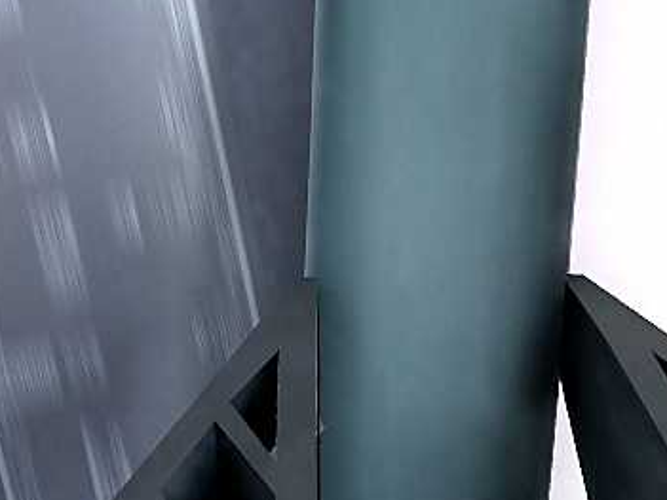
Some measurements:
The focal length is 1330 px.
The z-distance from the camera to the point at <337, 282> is 3 inches.
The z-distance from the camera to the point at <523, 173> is 3 inches.
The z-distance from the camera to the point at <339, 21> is 3 inches.
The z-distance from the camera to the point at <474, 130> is 3 inches.
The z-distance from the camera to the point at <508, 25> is 3 inches.
